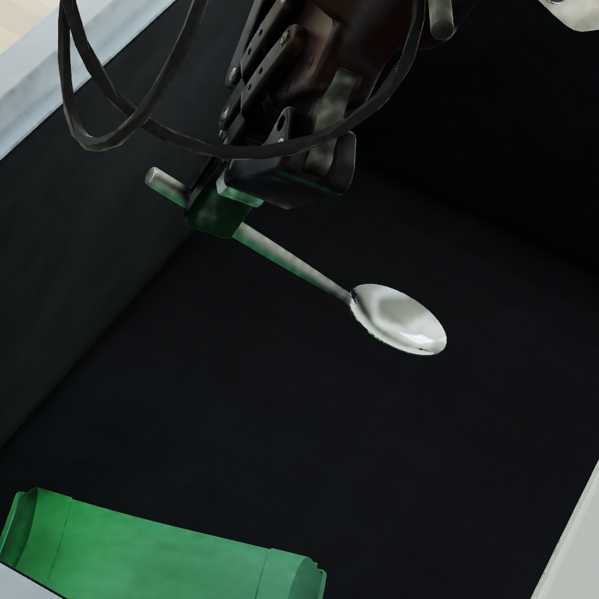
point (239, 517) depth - 73.9 centimetres.
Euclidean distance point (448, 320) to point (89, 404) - 21.5 centimetres.
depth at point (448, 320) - 85.5 centimetres.
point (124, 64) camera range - 67.1 centimetres.
